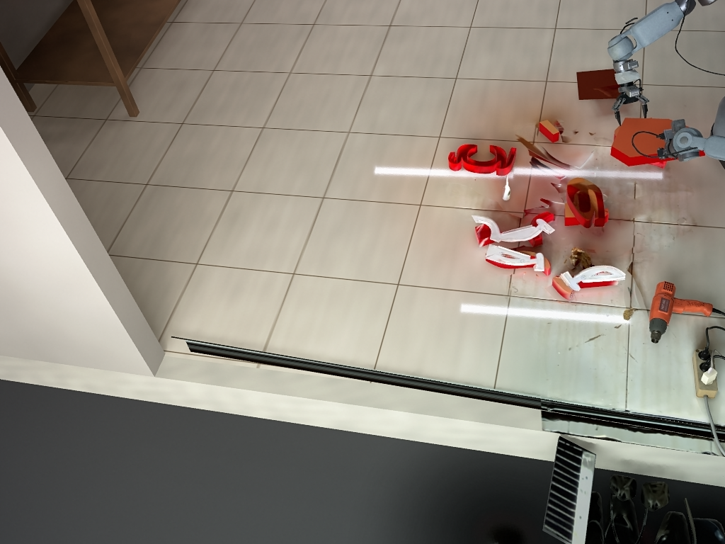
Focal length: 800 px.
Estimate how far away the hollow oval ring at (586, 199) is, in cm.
290.3
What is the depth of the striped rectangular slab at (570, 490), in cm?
246.6
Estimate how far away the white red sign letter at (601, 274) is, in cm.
276.6
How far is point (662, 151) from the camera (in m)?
2.883
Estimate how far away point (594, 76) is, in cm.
356.6
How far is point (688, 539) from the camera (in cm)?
232.6
